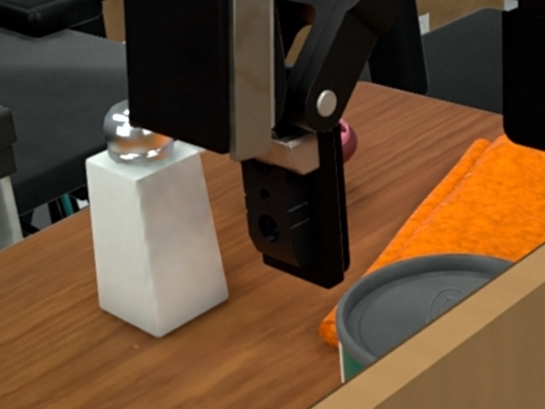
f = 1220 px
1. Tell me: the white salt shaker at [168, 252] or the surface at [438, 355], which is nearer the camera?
the surface at [438, 355]
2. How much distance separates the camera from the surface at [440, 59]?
1474 mm
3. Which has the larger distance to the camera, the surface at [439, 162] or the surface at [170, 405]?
the surface at [439, 162]
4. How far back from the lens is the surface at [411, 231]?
469 mm
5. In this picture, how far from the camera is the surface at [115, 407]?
402 mm
